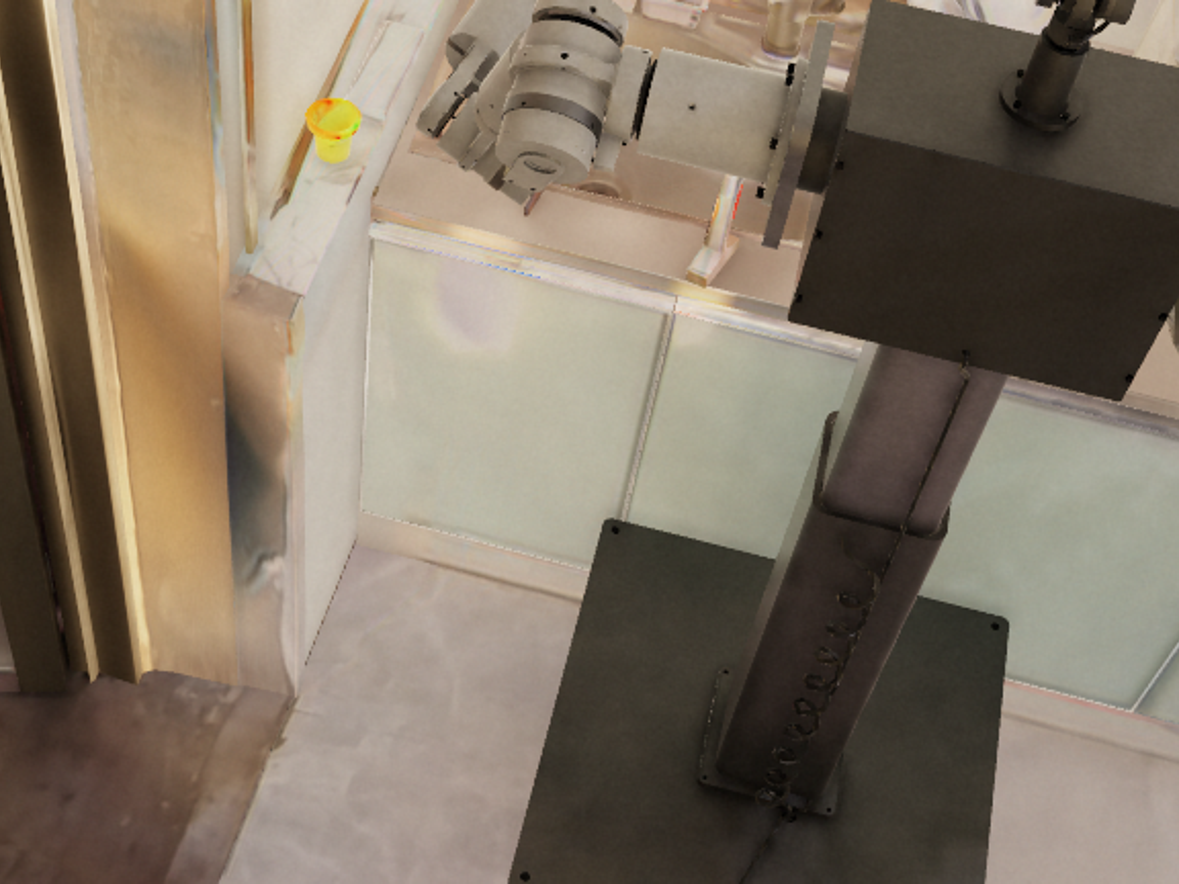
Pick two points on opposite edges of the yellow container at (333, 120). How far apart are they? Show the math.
Physical span ≈ 7.0 cm
Endpoints: (327, 98), (345, 157)
Apparent span = √((345 - 327)² + (157 - 98)²) = 62 px
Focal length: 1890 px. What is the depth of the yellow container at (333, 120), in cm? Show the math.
Depth = focal length · physical span / apparent span = 1890 · 7.0 / 62 = 213.4 cm
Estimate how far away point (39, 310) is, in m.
2.09
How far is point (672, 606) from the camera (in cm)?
253.3
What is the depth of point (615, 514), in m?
2.64
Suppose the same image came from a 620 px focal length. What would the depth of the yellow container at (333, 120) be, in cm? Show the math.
Depth = focal length · physical span / apparent span = 620 · 7.0 / 62 = 70.0 cm
